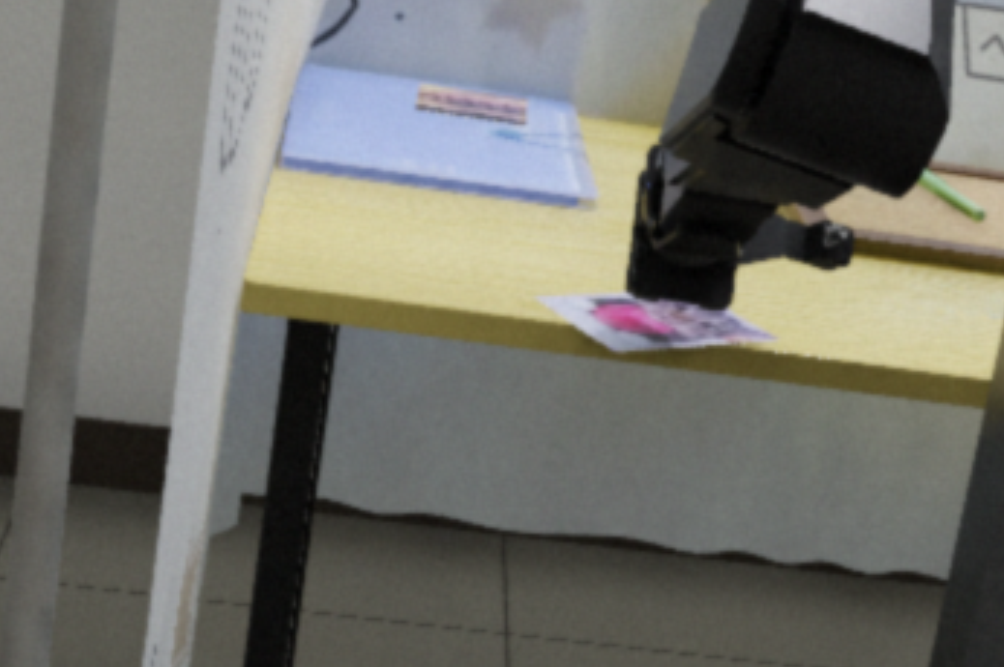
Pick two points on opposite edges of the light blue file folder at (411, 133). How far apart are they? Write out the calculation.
Real size ≈ 24.8 cm
Endpoints: (290, 116), (588, 158)
Size in the image = √((588 - 290)² + (158 - 116)²) = 301 px
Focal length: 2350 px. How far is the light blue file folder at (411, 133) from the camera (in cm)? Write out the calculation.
Distance = focal length × real size / size in the image = 2350 × 24.8 / 301 = 193.6 cm
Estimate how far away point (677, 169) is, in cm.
134.1
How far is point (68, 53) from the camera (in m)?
1.060
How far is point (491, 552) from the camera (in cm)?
300.6
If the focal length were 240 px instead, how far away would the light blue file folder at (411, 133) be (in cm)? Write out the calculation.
Distance = focal length × real size / size in the image = 240 × 24.8 / 301 = 19.8 cm
